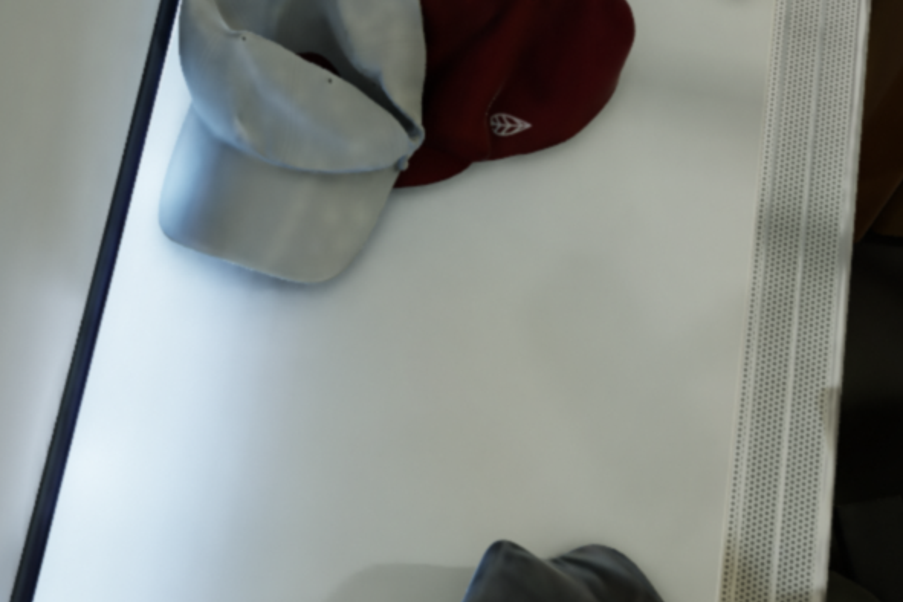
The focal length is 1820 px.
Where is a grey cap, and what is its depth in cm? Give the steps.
Pixel: (275, 126)
Edge pixels: (187, 87), (421, 112)
Apparent size = √((421 - 187)² + (112 - 87)²) = 235 px
Physical size ≈ 15.8 cm
Depth = focal length · physical size / apparent size = 1820 · 15.8 / 235 = 122.4 cm
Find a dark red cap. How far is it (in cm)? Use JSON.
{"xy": [512, 6], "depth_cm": 121.1}
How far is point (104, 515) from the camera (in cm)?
115.4
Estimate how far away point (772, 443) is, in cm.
141.6
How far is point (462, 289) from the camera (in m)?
1.246
